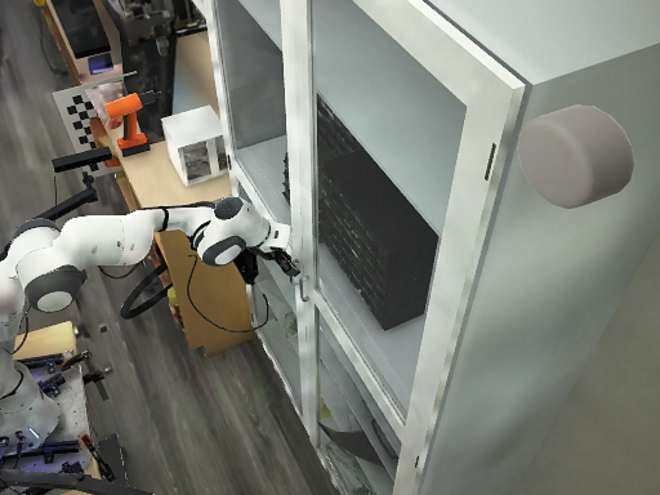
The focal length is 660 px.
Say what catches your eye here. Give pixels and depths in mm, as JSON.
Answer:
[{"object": "white box", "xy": [192, 141], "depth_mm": 2292}, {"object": "orange cordless drill", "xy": [126, 147], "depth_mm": 2483}]

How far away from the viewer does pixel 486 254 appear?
97.5 cm

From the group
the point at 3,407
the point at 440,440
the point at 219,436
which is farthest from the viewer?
the point at 219,436

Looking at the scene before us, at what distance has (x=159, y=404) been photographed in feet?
9.421

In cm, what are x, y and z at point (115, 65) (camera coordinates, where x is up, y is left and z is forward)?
(81.0, 95.3, 291.4)

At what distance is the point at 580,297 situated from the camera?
1.268 m

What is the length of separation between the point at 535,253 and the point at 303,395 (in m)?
1.549

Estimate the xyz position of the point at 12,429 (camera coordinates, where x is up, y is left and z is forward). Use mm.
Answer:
(-472, 822, 1699)

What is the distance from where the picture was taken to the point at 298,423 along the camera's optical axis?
2813 millimetres

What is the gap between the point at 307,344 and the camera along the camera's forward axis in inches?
82.46

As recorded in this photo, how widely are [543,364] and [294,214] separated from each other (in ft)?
2.335

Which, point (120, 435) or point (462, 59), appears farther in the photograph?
point (120, 435)

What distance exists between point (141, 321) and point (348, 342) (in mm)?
1772

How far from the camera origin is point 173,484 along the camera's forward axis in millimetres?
2637

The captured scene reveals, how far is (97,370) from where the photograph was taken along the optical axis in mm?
2018

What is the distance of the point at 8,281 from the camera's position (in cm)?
136.7

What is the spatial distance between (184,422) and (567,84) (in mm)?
2417

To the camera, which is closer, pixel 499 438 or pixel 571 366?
pixel 571 366
